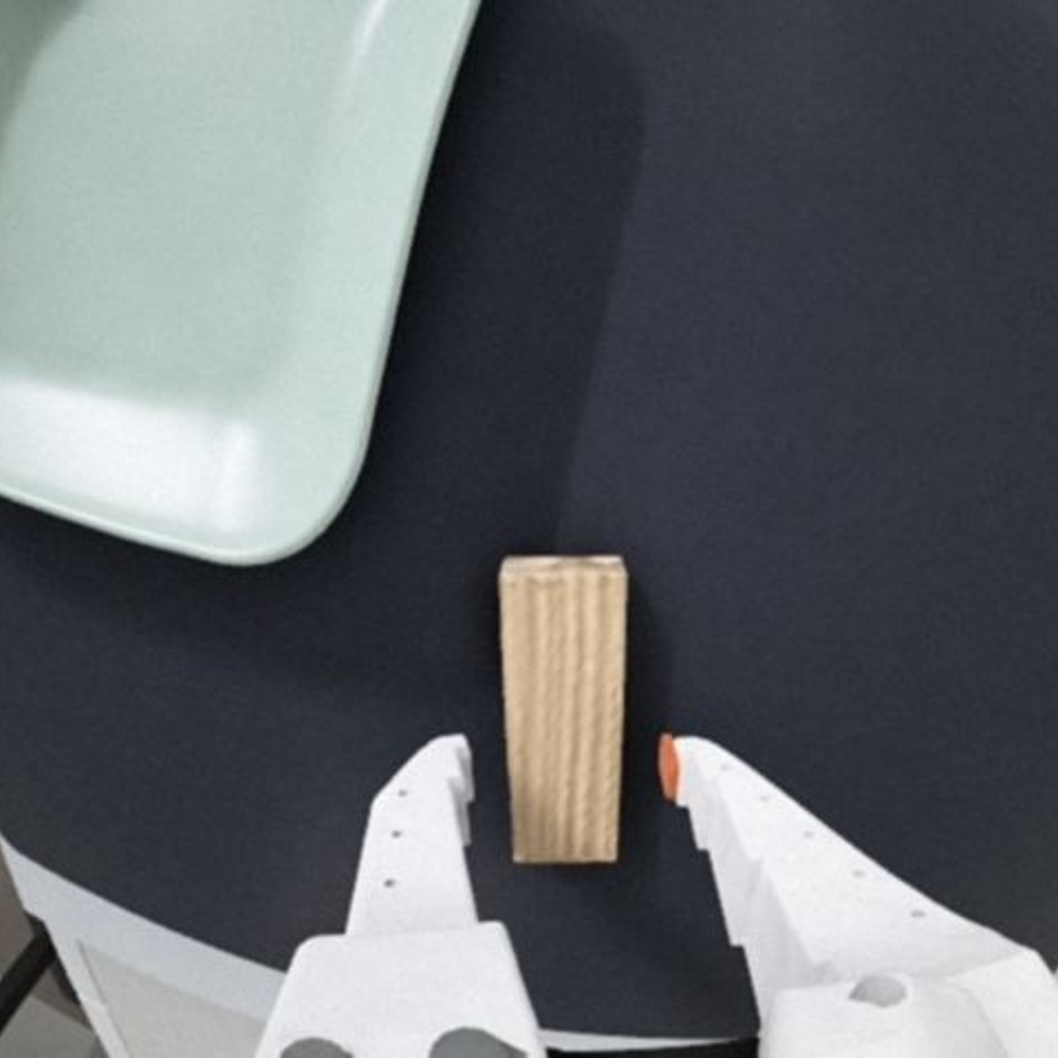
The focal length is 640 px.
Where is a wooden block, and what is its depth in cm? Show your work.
Pixel: (571, 779)
Edge pixels: (504, 709), (623, 709)
Span in the image = 623 - 504 = 119 px
Physical span ≈ 2.1 cm
Depth = focal length * physical span / span in the image = 640 * 2.1 / 119 = 11.3 cm
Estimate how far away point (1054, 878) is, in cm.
14.3
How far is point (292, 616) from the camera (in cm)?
11.9
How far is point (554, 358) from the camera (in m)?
0.11
